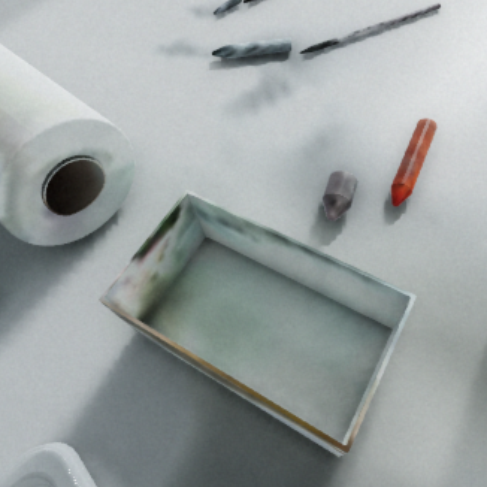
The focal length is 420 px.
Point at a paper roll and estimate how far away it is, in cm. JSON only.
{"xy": [51, 144], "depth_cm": 25.1}
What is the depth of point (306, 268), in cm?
25.8
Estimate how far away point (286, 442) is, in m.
0.240
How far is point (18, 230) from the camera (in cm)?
26.7
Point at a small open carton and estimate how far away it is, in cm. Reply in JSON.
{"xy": [250, 332], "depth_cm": 27.0}
